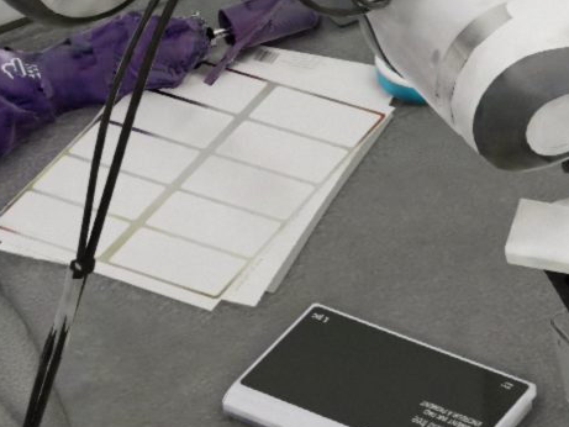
**Question:** In terms of distance from the camera, by what margin does the spot at pixel 419,385 exceed the spot at pixel 496,20? A rough figure will do. Say it as you would aloud.
**Answer:** thirty-eight centimetres

**Question:** Along the viewing direction, how far away is the spot at pixel 433,178? A rough figure will do. Say it as you would aloud.
**Answer:** two hundred sixty-one centimetres

**Question:** Can you tell how far the spot at pixel 262,88 is from the camera? A rough figure will do. Say it as you would aloud.
**Answer:** two hundred seventy-two centimetres

**Question:** What's the camera's distance to the spot at pixel 441,133? A rough figure will do. Say it as you would aloud.
**Answer:** two hundred sixty-five centimetres

**Question:** Judge whether the spot at pixel 412,339 lies more than 510 centimetres away from the camera. Write 1 for yes and 0 for no.
**Answer:** 0

**Question:** how far apart the spot at pixel 419,385 and the spot at pixel 262,88
A rough figure will do. Say it as you would aloud.
**Answer:** forty-one centimetres

**Question:** From the camera, how far is the spot at pixel 549,175? A rough figure will do. Say it as you would aloud.
**Answer:** two hundred sixty centimetres

